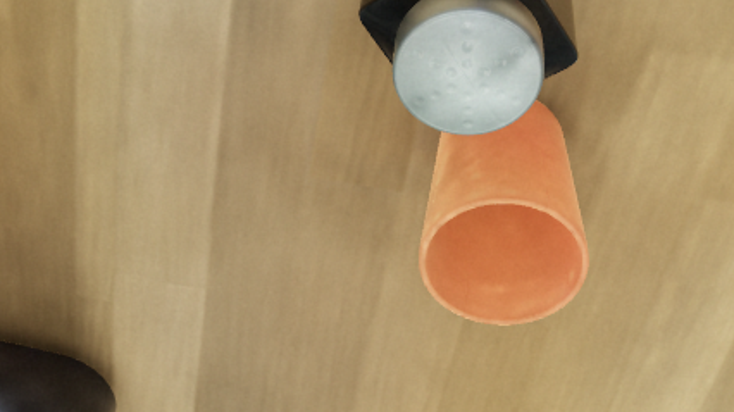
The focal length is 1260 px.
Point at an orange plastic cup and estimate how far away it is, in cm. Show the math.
Pixel: (507, 197)
Edges: (422, 235), (576, 201)
Size in pixels = √((576 - 422)² + (235 - 201)²) = 158 px
Physical size ≈ 3.8 cm
Distance from the camera = focal length × physical size / size in pixels = 1260 × 3.8 / 158 = 30.3 cm
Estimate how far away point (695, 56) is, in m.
0.321
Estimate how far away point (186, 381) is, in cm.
41.8
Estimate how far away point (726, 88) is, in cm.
32.6
